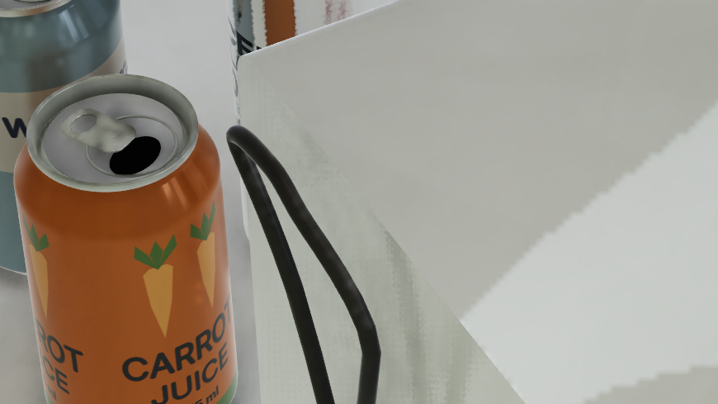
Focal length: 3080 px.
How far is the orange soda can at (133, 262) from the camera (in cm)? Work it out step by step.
Real size ≈ 6.5 cm
Endpoints: (26, 272), (227, 255)
Size in the image = √((227 − 26)² + (272 − 255)²) = 202 px
Depth = focal length × real size / size in the image = 3080 × 6.5 / 202 = 99.1 cm
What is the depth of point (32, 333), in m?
1.08
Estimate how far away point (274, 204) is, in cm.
71.7
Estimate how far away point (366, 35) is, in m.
0.70
